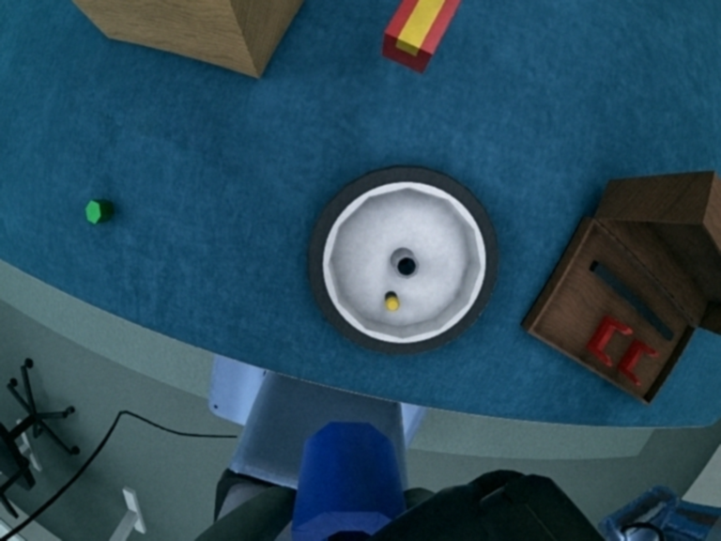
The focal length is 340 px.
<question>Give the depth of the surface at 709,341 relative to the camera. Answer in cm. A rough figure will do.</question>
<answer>29 centimeters</answer>
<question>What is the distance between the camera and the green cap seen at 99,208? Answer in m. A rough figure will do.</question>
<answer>0.23 meters</answer>
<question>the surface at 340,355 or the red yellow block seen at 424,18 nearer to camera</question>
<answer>The red yellow block seen at 424,18</answer>
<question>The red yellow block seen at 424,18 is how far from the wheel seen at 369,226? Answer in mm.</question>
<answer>177 millimeters</answer>
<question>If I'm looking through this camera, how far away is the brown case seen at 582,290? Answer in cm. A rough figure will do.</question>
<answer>26 centimeters</answer>
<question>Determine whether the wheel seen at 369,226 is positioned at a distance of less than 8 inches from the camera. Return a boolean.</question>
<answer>False</answer>
